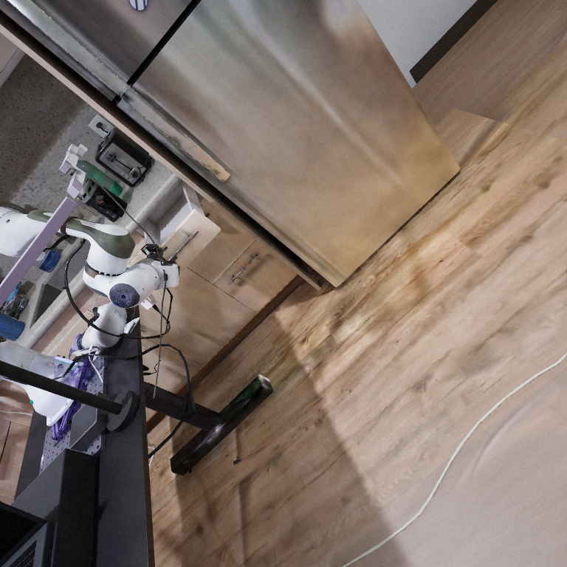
does the spot at pixel (362,198) sit further than 2 m away from the lens
(yes/no)
Answer:
No
What's the z-distance of the spot at pixel (196,88) from the camera? Reply in plain English.
Answer:
Looks like 1.25 m.
Depth of the spot at pixel (178,554) from the viewer? Reply in plain English.
Answer:
It's about 1.71 m away.
I need to know which of the fridge door at (363,164) and the spot at pixel (222,85) is farther from the camera. Reply in plain English.
Answer:
The fridge door at (363,164), I'd say.
Tell me the distance from the camera to the spot at pixel (431,497). Reply in plain English.
Answer:
Close to 1.18 m.
What depth would a depth sensor at the camera report for the spot at pixel (428,540)? Reply in plain English.
Answer:
The depth is 1.13 m.
Determine the distance from the spot at pixel (362,198) to the fridge door at (363,164). Reply in plain English.
Answer:
About 0.14 m.
